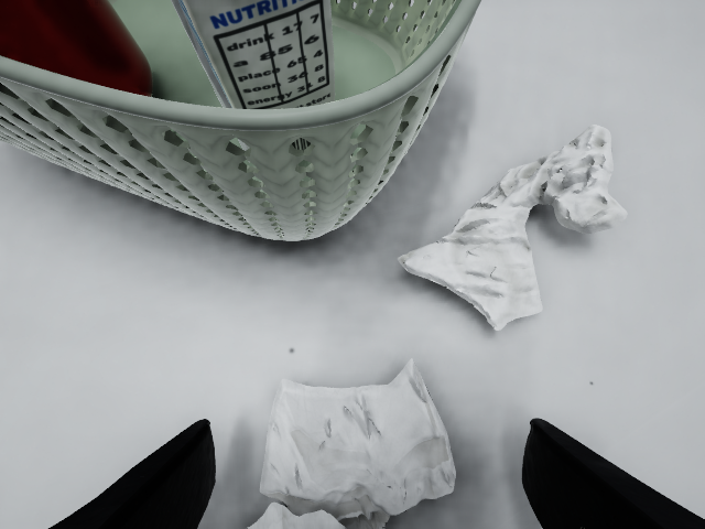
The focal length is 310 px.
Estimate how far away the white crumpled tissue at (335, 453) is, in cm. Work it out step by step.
True size ≈ 6.6 cm
Edge pixels: (263, 465), (447, 435)
Size in pixels = √((447 - 263)² + (465 - 435)²) = 186 px
Distance = focal length · true size / size in pixels = 310 · 6.6 / 186 = 11.0 cm
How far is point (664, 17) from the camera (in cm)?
18.4
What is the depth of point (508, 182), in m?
0.141
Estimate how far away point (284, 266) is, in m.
0.136
